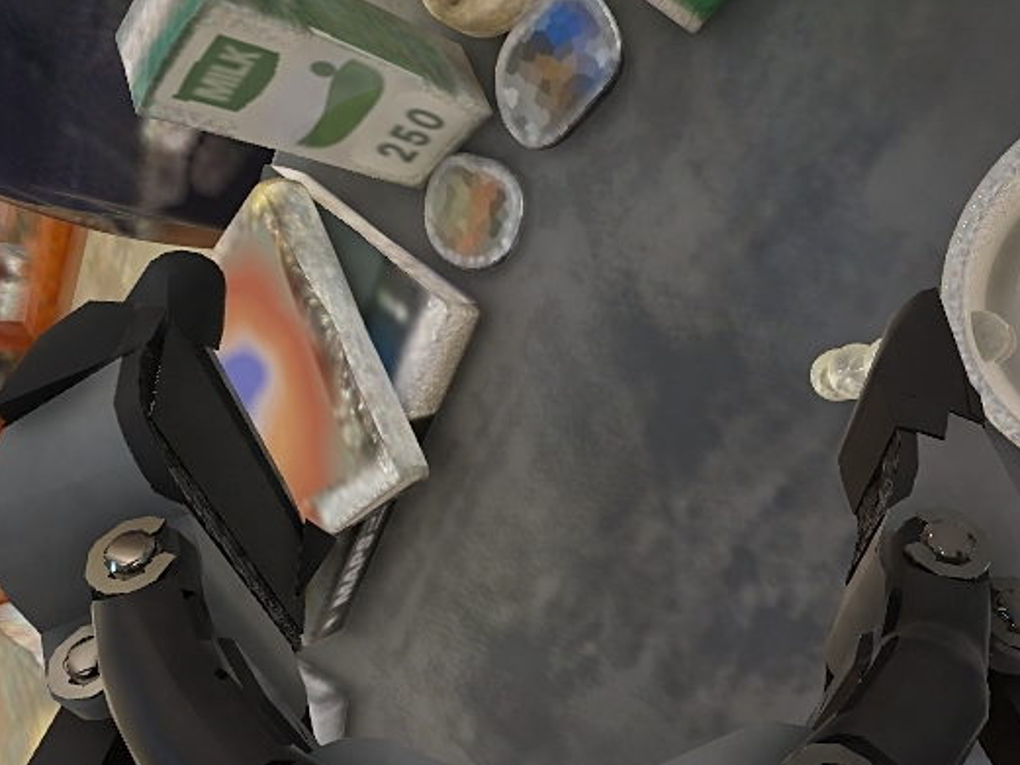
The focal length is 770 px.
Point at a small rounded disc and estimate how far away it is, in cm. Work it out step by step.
Location: (482, 229)
Edge pixels: (460, 267), (487, 158)
Apparent size = √((487 − 460)² + (267 − 158)²) = 112 px
Real size ≈ 4.9 cm
Distance from the camera = focal length × real size / apparent size = 770 × 4.9 / 112 = 33.7 cm
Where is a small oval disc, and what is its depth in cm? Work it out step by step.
Location: (547, 90)
Edge pixels: (503, 120), (610, 12)
Apparent size = √((610 − 503)² + (120 − 12)²) = 152 px
Real size ≈ 6.3 cm
Distance from the camera = focal length × real size / apparent size = 770 × 6.3 / 152 = 31.9 cm
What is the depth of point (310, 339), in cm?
34.9
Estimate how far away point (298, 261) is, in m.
0.35
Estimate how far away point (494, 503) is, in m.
0.36
